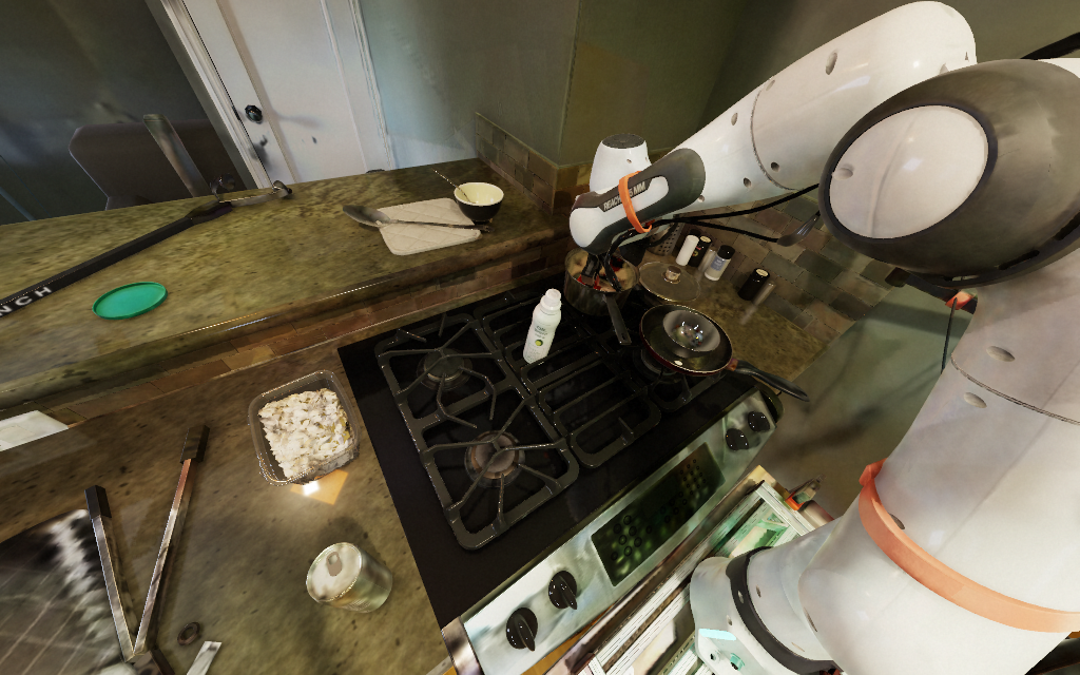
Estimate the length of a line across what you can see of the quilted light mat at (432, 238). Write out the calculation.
Real span ≈ 20.7 cm
Edges: (383, 238), (480, 238)
Apparent span = 480 − 383 = 97 px
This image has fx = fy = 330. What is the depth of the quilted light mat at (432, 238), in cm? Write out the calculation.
Depth = focal length × real span / apparent span = 330 × 20.7 / 97 = 70.4 cm
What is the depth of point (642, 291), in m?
0.902
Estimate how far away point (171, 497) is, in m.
0.514
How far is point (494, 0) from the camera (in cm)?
78.1
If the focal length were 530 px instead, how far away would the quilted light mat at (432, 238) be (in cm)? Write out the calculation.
Depth = focal length × real span / apparent span = 530 × 20.7 / 97 = 113.1 cm
